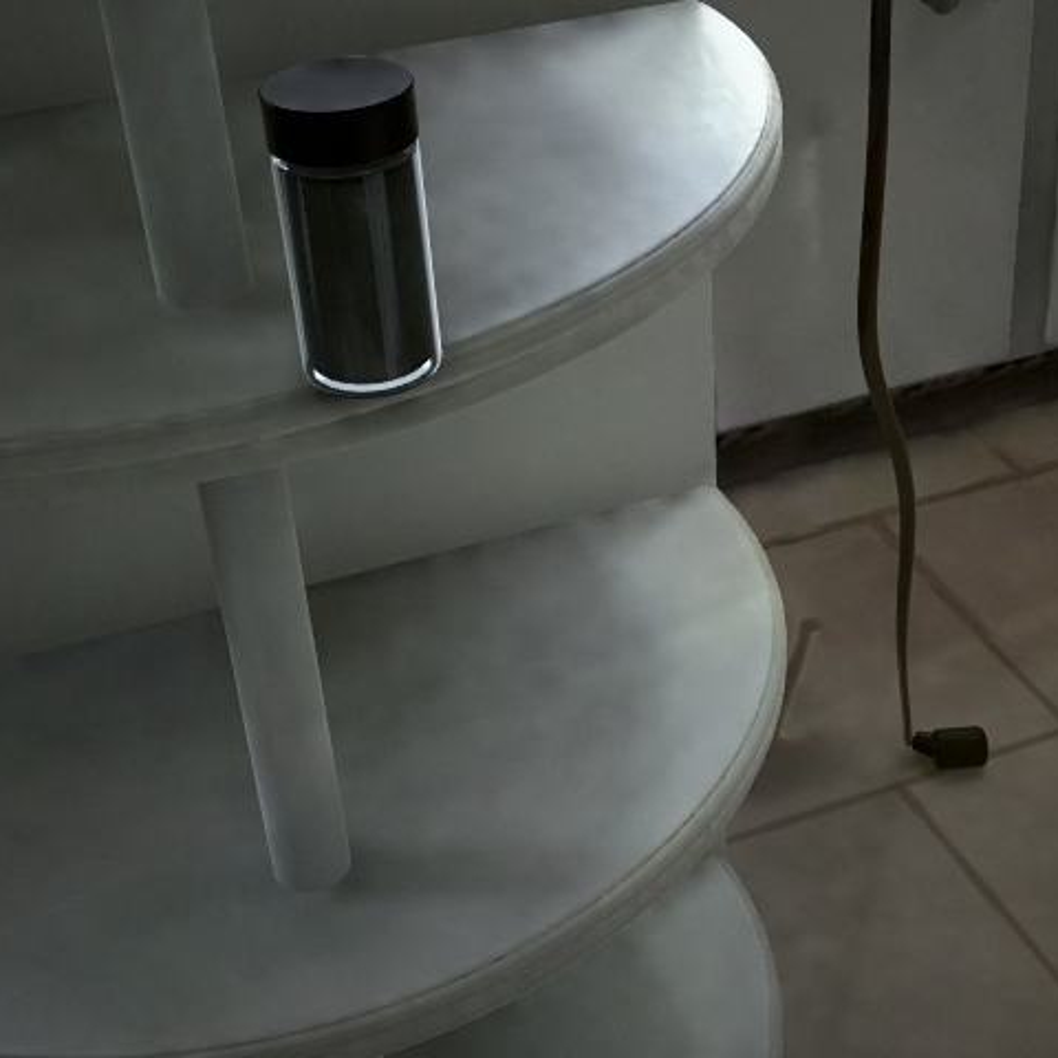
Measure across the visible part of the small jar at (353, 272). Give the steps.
Real size ≈ 4.2 cm
Opposite edges: (288, 280), (431, 264)
Size in the image = √((431 - 288)² + (280 - 264)²) = 144 px
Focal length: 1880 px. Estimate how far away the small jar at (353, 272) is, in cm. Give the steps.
Distance from the camera = focal length · real size / size in the image = 1880 · 4.2 / 144 = 54.8 cm
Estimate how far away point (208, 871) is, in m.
0.781
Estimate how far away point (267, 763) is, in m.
0.732
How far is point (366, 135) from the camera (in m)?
0.519
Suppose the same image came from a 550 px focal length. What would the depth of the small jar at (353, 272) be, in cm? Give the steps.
Distance from the camera = focal length · real size / size in the image = 550 · 4.2 / 144 = 16.0 cm
